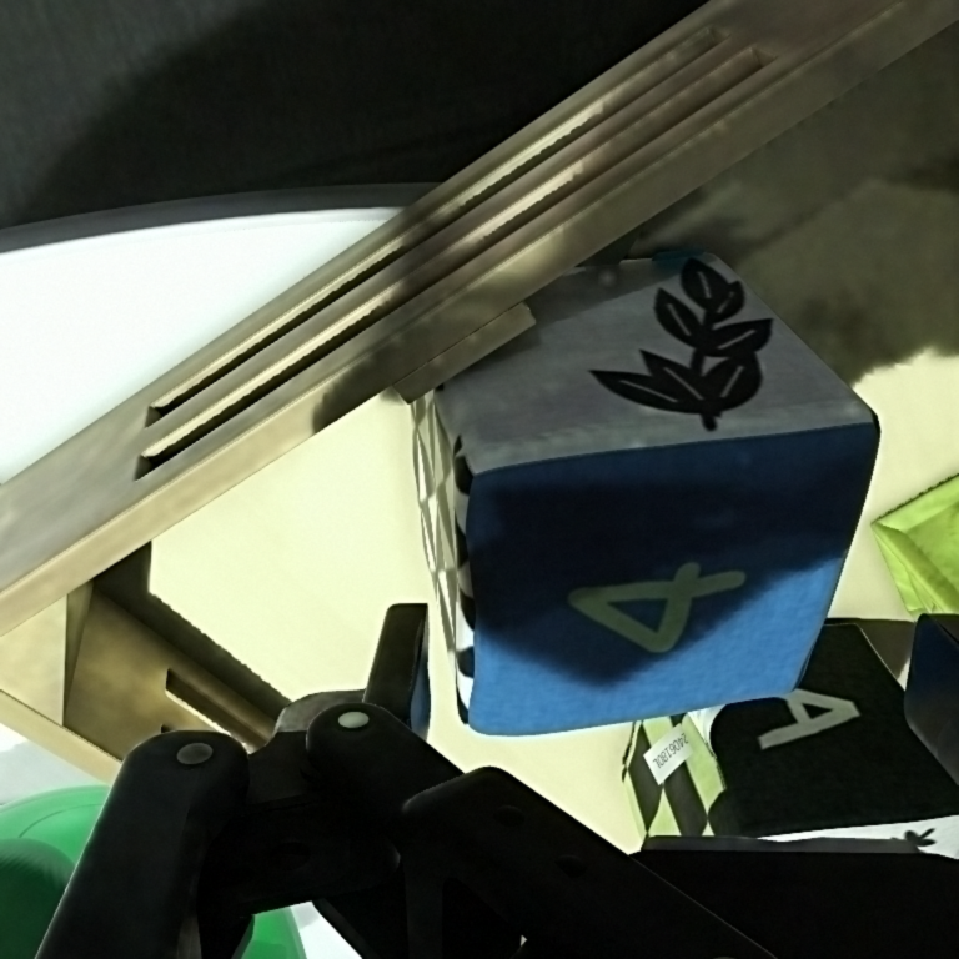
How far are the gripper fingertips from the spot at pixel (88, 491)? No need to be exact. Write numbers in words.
Twelve centimetres.
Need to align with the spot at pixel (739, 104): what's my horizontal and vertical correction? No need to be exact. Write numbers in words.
Right by one centimetre, up by nine centimetres.
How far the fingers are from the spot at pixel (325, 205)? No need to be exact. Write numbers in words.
Twelve centimetres.
